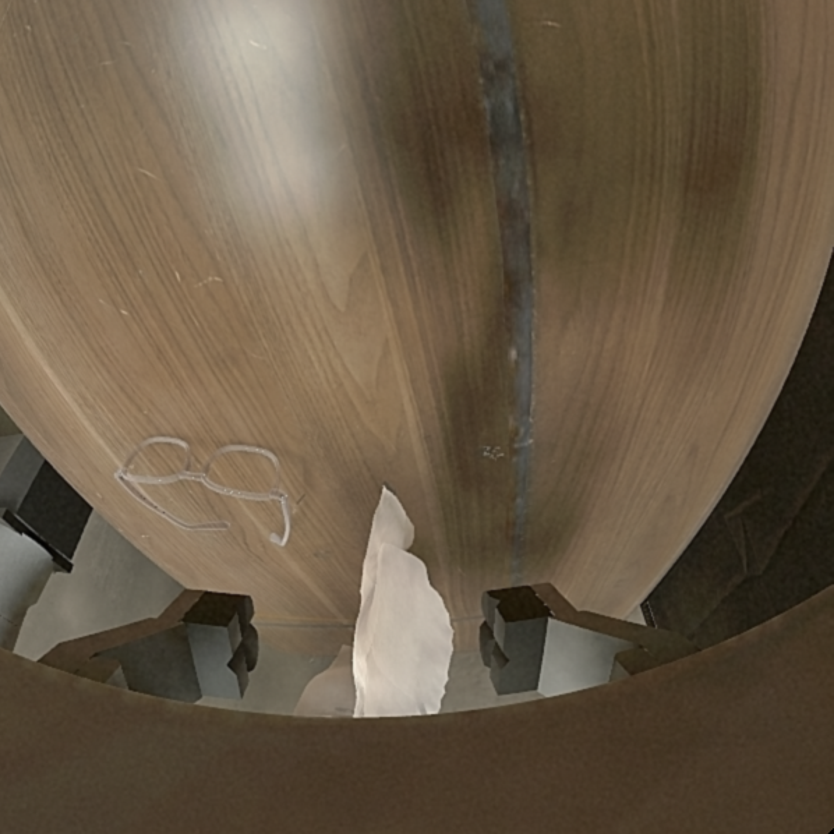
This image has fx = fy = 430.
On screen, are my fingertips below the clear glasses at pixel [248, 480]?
yes
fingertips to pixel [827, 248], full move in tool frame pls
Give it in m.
right by 0.333, up by 0.156 and forward by 0.087
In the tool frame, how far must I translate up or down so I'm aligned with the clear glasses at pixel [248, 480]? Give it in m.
down by 0.014
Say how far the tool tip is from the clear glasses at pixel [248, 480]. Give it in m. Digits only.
0.236
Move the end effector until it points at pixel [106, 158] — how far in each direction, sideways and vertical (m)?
left by 0.144 and up by 0.177
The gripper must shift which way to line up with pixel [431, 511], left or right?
right
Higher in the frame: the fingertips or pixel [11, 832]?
the fingertips
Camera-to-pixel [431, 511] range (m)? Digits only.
0.383
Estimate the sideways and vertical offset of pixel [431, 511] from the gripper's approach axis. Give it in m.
right by 0.056 and down by 0.058
